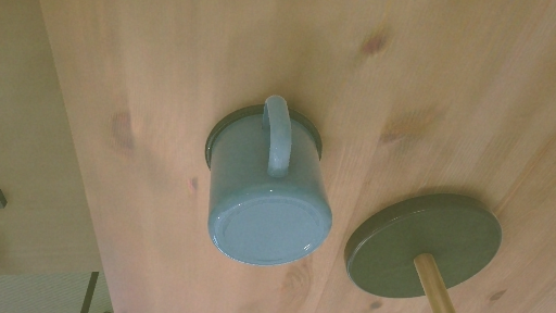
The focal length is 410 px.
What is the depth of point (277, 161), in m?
0.238
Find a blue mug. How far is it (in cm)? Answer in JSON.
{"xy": [243, 162], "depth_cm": 25.8}
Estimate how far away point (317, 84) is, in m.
0.289
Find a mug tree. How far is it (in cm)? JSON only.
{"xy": [422, 262], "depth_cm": 40.2}
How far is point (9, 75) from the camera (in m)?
0.438
